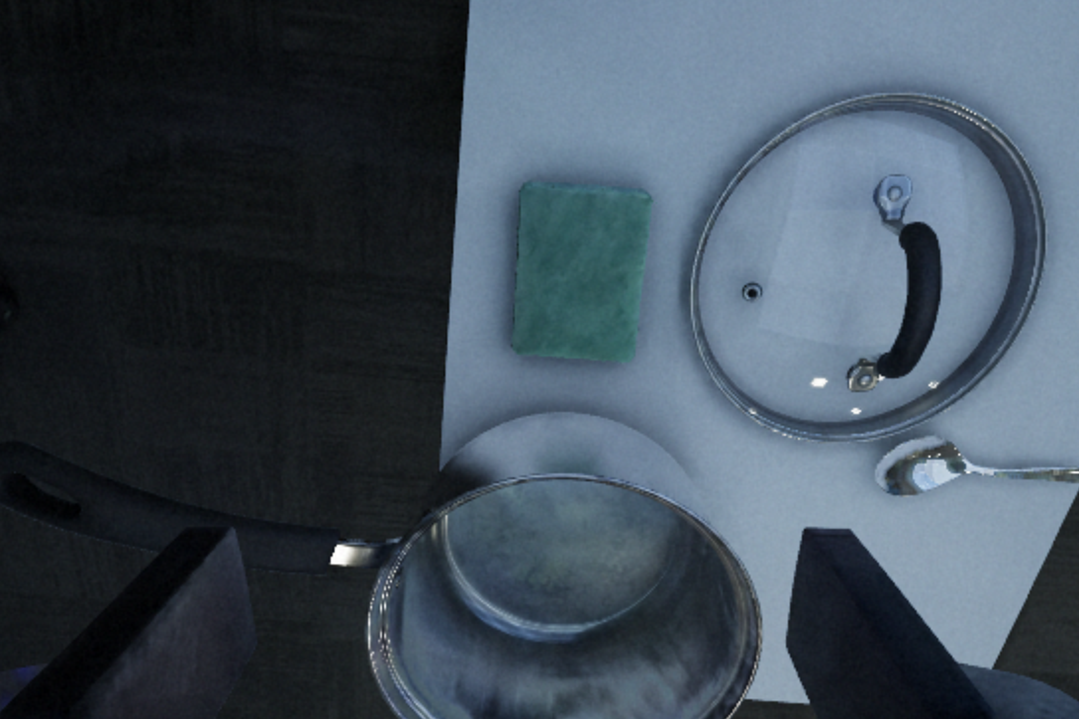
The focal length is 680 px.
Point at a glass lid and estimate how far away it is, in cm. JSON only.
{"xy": [802, 284], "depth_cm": 31.3}
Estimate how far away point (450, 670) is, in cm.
36.5
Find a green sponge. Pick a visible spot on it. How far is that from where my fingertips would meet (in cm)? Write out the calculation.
Where the fingertips would meet: at (523, 547), depth: about 11.1 cm
Green sponge: at (563, 260), depth: about 31.9 cm
Ahead = object depth - fingertip depth = 31.9 - 11.1 = 20.8 cm
Right of the fingertips: about 1.0 cm
Down from the fingertips: about -9.6 cm
Straight-line distance = sqrt(ahead^2 + right^2 + down^2) = sqrt(20.8^2 + 1.0^2 + (-9.6)^2) = 22.9 cm
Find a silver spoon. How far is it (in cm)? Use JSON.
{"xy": [913, 470], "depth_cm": 37.6}
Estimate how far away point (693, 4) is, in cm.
29.4
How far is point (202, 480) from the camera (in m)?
1.08
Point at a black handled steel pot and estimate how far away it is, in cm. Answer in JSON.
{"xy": [577, 597], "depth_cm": 40.8}
